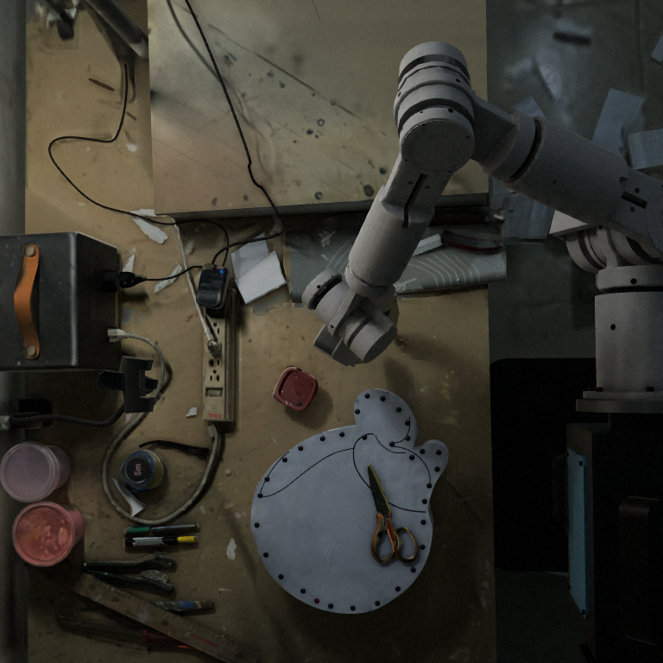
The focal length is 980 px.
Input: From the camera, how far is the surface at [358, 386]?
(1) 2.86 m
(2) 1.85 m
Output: (2)
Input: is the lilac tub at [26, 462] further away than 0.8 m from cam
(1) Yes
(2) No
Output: (1)
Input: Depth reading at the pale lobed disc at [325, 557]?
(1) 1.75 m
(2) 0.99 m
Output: (1)
